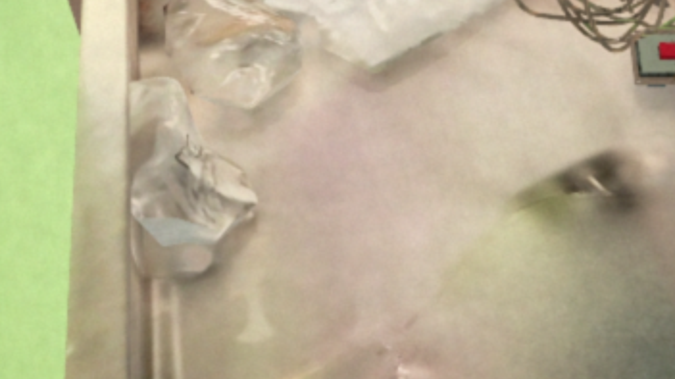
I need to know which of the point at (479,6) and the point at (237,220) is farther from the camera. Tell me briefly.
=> Probably the point at (479,6).
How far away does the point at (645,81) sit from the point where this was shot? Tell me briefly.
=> 1.098 metres or so.
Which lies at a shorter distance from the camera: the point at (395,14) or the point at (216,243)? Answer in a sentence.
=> It's the point at (216,243).
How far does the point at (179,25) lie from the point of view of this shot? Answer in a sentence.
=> Its depth is about 1.204 metres.
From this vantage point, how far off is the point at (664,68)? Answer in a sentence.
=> That's 1.101 metres.
